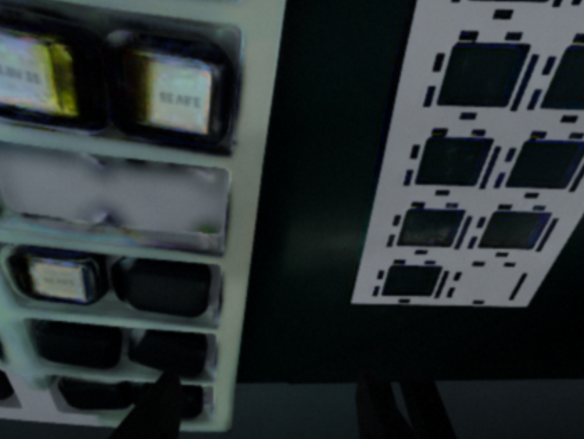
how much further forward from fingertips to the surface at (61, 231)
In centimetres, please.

approx. 9.0 centimetres

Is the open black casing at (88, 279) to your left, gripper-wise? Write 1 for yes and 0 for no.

1

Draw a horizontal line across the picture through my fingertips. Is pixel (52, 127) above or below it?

above

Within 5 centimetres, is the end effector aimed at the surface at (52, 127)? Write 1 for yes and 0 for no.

0

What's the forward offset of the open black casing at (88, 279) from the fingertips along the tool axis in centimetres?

approx. 8.4 centimetres

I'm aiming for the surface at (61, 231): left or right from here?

left

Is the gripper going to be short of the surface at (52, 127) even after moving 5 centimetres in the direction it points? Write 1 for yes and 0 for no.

1

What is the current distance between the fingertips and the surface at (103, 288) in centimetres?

approx. 14.2 centimetres

